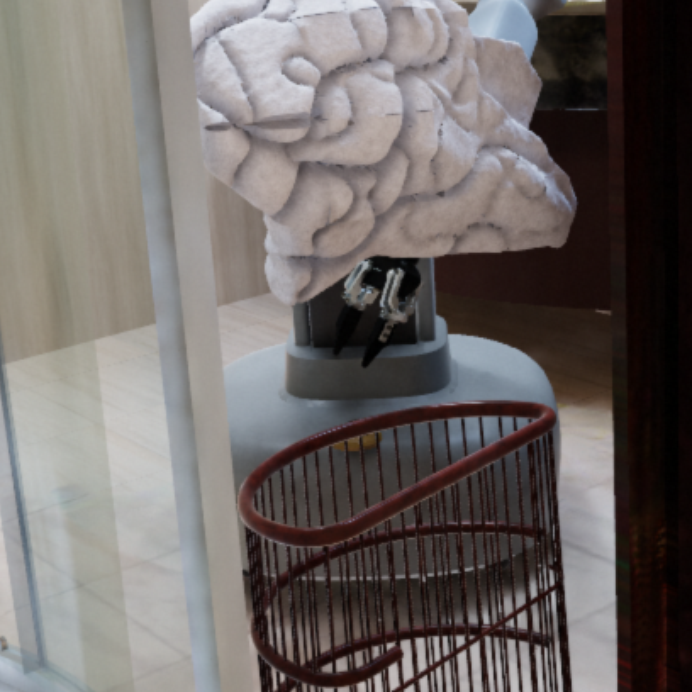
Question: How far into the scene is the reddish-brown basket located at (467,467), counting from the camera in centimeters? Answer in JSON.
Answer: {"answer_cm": 162}

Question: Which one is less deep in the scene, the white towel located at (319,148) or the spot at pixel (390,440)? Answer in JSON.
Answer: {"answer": "white towel located at (319,148)"}

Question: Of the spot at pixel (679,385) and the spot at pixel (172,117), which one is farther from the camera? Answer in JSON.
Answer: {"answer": "spot at pixel (679,385)"}

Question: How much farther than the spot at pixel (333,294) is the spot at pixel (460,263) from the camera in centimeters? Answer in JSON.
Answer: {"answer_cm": 66}

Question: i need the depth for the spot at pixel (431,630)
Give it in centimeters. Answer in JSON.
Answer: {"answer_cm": 191}

